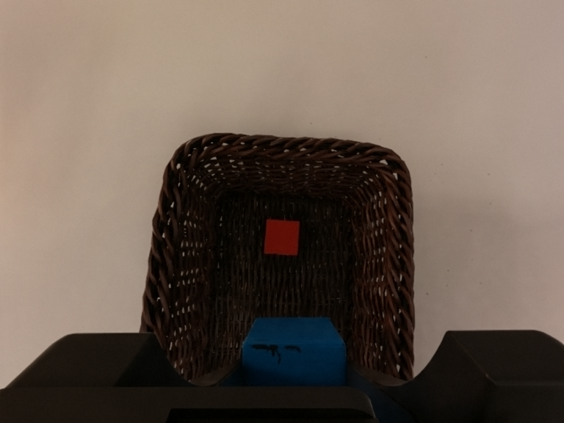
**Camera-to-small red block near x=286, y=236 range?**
about 0.205m

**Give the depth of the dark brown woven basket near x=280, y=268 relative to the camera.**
about 0.228m

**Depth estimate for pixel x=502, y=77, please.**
about 0.272m

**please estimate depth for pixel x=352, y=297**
about 0.224m

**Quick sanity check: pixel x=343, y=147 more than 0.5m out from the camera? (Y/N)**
N

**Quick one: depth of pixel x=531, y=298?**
about 0.236m

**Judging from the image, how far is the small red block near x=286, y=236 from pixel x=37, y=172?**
about 0.290m

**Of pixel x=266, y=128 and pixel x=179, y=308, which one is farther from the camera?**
pixel x=266, y=128

